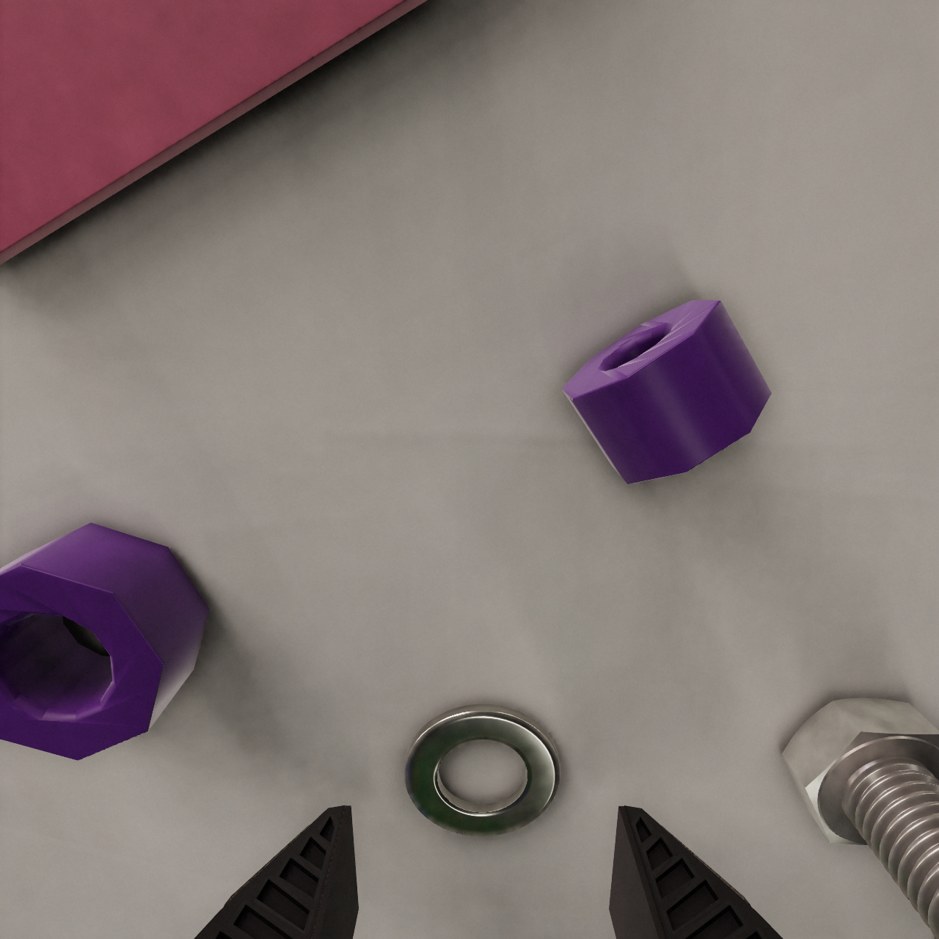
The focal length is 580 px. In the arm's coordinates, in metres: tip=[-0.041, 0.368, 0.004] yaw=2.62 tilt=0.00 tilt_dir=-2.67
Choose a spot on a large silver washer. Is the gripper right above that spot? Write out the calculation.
Large silver washer: pixel (437, 800)
Going straight down, the gripper lands at: (481, 765)
Gap right in the picture ≈ -0.010 m
Gap up in the picture ≈ -0.007 m
Picture right, in the arm's axes = (cos(yaw), sin(yaw)) = (cos(2.62), sin(2.62)) = (-0.867, 0.498)
Picture up, in the arm's axes = (-sin(yaw), cos(yaw)) = (-0.498, -0.867)
Move = gap right × picture right + gap up × picture up = -0.010 × (-0.867, 0.498) + (-0.007) × (-0.498, -0.867) = (0.012, 0.001) m
Goal = tip + move = (-0.041, 0.368) + (0.012, 0.001) = (-0.029, 0.369) m
Distance to move = √(0.012² + 0.001²) = 0.012 m
Lined up (within 0.02 m)? 0.012 < 0.02, so yes
